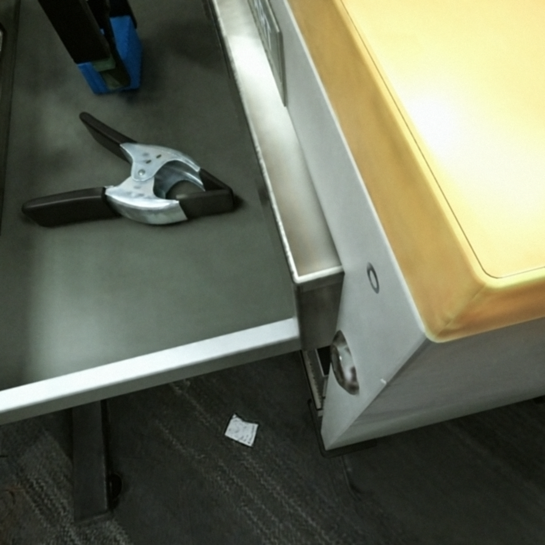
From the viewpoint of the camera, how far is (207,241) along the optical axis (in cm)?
29.0

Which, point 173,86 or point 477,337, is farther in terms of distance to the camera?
point 173,86

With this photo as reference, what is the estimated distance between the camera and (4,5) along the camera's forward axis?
41.1cm

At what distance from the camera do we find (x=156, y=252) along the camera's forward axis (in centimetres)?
29.0

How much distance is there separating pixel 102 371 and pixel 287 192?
0.138m

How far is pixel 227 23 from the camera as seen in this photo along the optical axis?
0.509 ft

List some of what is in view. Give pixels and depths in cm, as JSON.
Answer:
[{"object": "silver black spring clamp", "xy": [154, 184], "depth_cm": 30.2}]

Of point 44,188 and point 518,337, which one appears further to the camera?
point 44,188

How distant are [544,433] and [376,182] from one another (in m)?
0.969

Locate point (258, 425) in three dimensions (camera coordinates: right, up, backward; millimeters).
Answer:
(-31, -332, -858)

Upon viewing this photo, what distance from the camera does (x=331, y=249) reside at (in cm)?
10.7

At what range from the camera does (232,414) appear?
873mm

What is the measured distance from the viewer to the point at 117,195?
0.284 metres

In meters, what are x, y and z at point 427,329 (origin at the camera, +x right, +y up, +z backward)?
(0.022, -0.008, -0.056)

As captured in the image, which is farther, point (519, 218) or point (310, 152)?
point (310, 152)

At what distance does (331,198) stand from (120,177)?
0.899 feet

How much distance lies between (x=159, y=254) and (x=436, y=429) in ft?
2.489

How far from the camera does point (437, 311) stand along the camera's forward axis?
0.166ft
